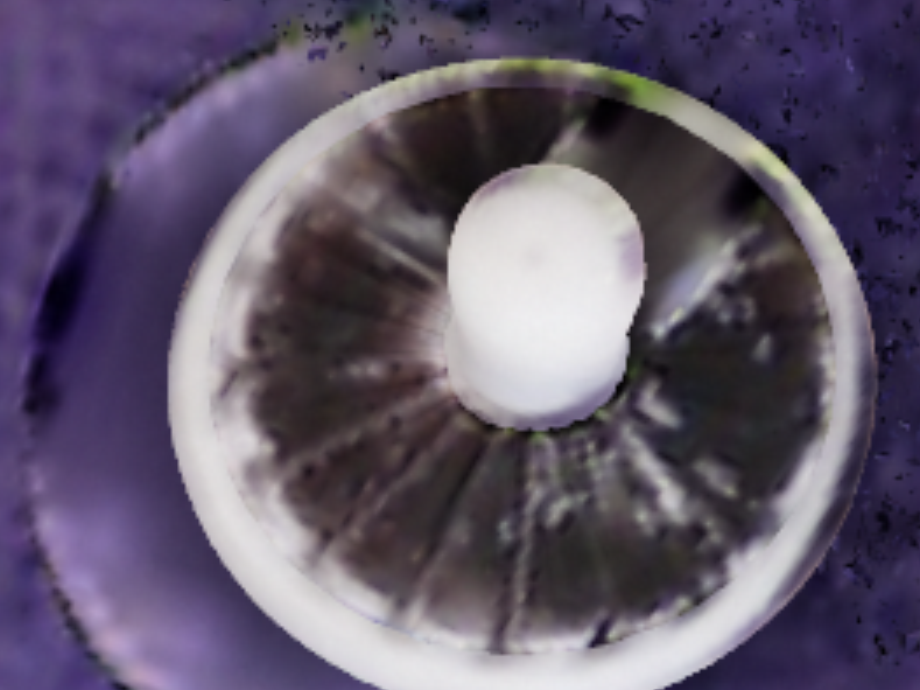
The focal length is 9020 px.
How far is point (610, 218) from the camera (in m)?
0.589
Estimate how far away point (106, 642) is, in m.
0.615
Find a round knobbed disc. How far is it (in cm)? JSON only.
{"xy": [432, 418], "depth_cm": 60.5}
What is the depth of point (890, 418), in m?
0.621
